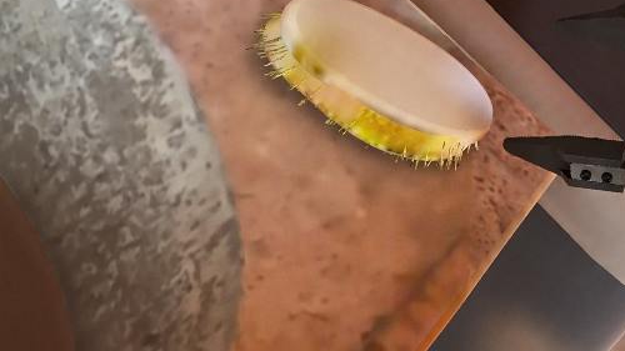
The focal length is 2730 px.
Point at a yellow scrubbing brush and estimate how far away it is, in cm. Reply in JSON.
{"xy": [383, 88], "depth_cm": 131.2}
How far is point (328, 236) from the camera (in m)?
1.285
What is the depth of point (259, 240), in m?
1.266
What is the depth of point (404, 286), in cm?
128.7
